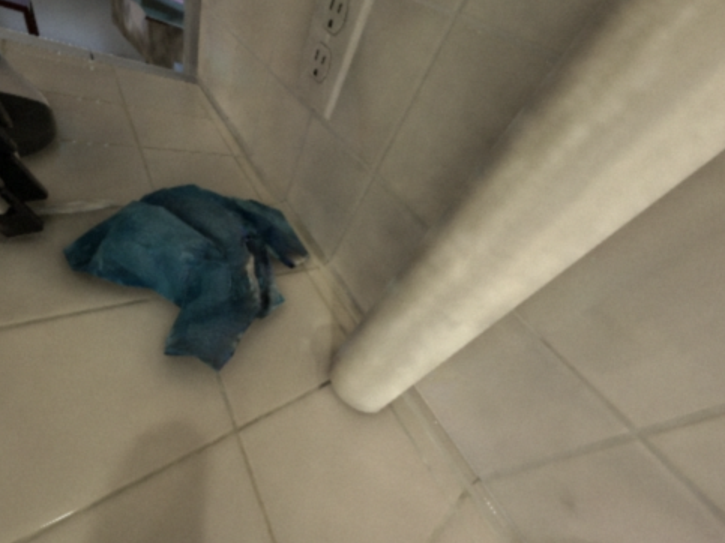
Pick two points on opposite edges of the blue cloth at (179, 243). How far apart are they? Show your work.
Physical span ≈ 13.3 cm
Edges: (133, 201), (261, 318)
Span in pixels = √((261 - 133)² + (318 - 201)²) = 173 px
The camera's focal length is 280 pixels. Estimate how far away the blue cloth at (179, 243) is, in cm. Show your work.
Distance from the camera = focal length · physical span / span in pixels = 280 · 13.3 / 173 = 21.5 cm
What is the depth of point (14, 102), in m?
0.249
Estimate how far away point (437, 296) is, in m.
0.135
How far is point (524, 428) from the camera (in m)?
0.176
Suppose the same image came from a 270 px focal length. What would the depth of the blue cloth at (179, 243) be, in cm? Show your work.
Distance from the camera = focal length · physical span / span in pixels = 270 · 13.3 / 173 = 20.8 cm
